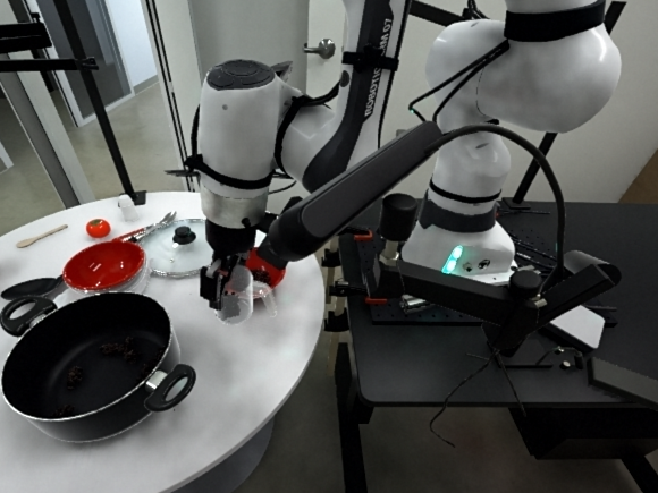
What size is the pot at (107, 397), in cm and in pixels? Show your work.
Actual size ≈ 25.7 cm
Edge pixels: (93, 294), (101, 439)
Apparent size = √((101 - 93)² + (439 - 294)²) = 145 px
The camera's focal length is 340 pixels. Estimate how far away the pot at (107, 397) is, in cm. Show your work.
Depth = focal length × actual size / apparent size = 340 × 25.7 / 145 = 60.3 cm
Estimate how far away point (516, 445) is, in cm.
123.0
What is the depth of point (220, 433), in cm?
54.8
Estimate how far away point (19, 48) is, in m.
0.835
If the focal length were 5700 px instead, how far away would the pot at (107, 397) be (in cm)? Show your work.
Depth = focal length × actual size / apparent size = 5700 × 25.7 / 145 = 1010.3 cm
